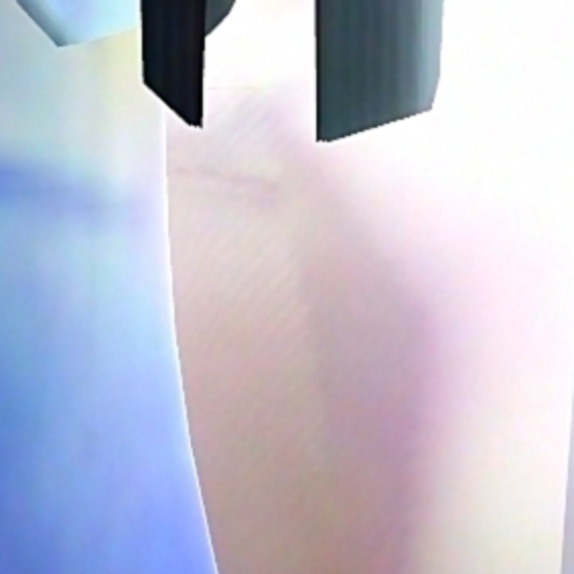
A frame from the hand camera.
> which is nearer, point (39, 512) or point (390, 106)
The closer one is point (390, 106).
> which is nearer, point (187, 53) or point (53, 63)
The closer one is point (187, 53).
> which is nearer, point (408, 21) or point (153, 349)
The closer one is point (408, 21).
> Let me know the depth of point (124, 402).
Point (124, 402) sits about 13.4 inches away.
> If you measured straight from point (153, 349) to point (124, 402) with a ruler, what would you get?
Just about 0.8 inches.
